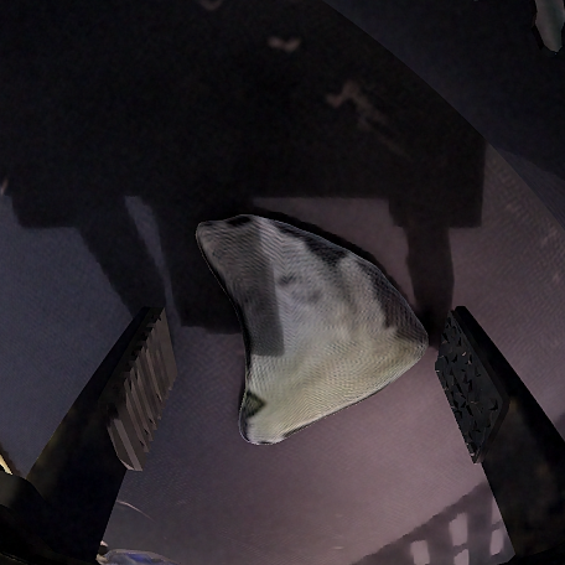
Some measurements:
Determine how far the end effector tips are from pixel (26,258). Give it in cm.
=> 9.5 cm from the fingertips.
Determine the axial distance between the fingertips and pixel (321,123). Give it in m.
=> 0.012 m ahead.
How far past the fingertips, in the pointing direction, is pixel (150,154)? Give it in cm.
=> I'd say 1.2 cm.
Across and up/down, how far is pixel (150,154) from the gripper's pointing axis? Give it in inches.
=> It's 1.6 in to the left and 2.1 in up.
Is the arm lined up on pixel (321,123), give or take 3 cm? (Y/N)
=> N
